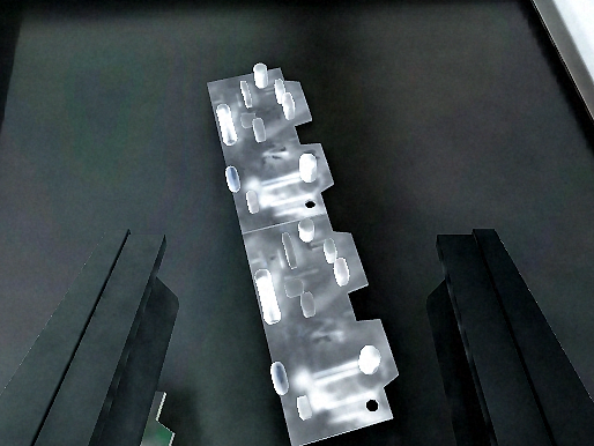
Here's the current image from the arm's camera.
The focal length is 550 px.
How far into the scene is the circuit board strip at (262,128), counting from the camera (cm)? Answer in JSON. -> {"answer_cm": 22.1}
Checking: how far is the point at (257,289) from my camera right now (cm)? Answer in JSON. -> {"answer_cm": 19.8}
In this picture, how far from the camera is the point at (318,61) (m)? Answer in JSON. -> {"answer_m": 0.250}
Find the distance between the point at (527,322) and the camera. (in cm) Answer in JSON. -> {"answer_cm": 9.3}
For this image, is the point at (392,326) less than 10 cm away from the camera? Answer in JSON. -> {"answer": false}
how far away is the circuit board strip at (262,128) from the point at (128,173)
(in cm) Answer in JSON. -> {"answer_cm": 5.7}
